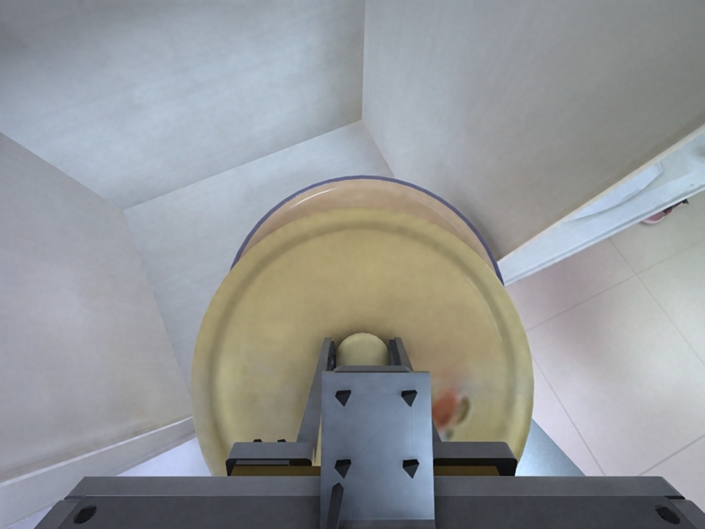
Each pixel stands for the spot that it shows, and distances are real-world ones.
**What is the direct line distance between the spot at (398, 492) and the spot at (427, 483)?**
7 millimeters.

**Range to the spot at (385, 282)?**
212 millimeters.

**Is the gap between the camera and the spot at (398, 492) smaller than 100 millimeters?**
Yes.

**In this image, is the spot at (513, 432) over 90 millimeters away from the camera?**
Yes.

